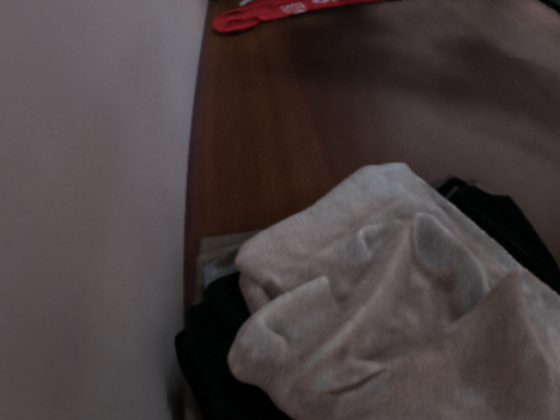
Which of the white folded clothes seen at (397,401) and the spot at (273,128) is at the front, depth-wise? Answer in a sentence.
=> Between the white folded clothes seen at (397,401) and the spot at (273,128), the one that comes first in depth is the white folded clothes seen at (397,401).
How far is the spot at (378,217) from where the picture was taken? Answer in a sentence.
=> Looking through the camera, the spot at (378,217) is about 210 mm away.
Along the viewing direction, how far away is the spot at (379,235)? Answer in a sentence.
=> The depth of the spot at (379,235) is 200 mm.
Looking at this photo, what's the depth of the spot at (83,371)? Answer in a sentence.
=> In camera coordinates, the spot at (83,371) has a depth of 138 mm.
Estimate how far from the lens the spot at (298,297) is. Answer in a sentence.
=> The spot at (298,297) is at a depth of 171 mm.
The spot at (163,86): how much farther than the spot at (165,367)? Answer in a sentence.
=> The distance from the camera to the spot at (163,86) exceeds that to the spot at (165,367) by 138 mm.
